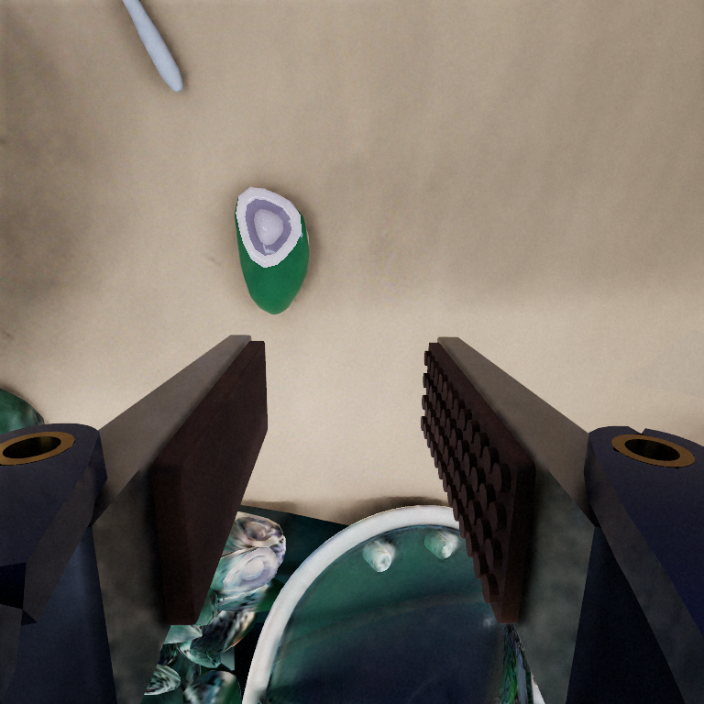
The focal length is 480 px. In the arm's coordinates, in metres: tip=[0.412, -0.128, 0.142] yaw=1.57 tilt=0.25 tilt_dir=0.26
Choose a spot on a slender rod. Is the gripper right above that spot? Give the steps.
Slender rod: at (154, 49)
Where the gripper would land: (330, 271)
Gap right in the image ≈ -0.045 m
Gap up in the image ≈ 0.063 m
Image right, in the arm's axes = (cos(yaw), sin(yaw)) = (cos(1.57), sin(1.57)) = (0.001, 1.000)
Image up, in the arm's axes = (-sin(yaw), cos(yaw)) = (-1.000, 0.001)
Move = gap right · image right + gap up · image up = -0.045 · (0.001, 1.000) + 0.063 · (-1.000, 0.001) = (-0.063, -0.045) m
New position = tip + move = (0.412, -0.128) + (-0.063, -0.045) = (0.349, -0.173) m
Length of the move = √((-0.063)² + (-0.045)²) = 0.077 m
Lined up (within 0.02 m)? 0.077 ≥ 0.02, so no
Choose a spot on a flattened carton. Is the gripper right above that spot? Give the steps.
Flattened carton: at (681, 368)
Where the gripper would land: (330, 271)
Gap right in the image ≈ 0.144 m
Gap up in the image ≈ -0.044 m
Image right, in the arm's axes = (cos(yaw), sin(yaw)) = (cos(1.57), sin(1.57)) = (0.001, 1.000)
Image up, in the arm's axes = (-sin(yaw), cos(yaw)) = (-1.000, 0.001)
Move = gap right · image right + gap up · image up = 0.144 · (0.001, 1.000) + (-0.044) · (-1.000, 0.001) = (0.044, 0.144) m
New position = tip + move = (0.412, -0.128) + (0.044, 0.144) = (0.456, 0.016) m
Length of the move = √(0.044² + 0.144²) = 0.151 m
Lined up (within 0.02 m)? 0.151 ≥ 0.02, so no
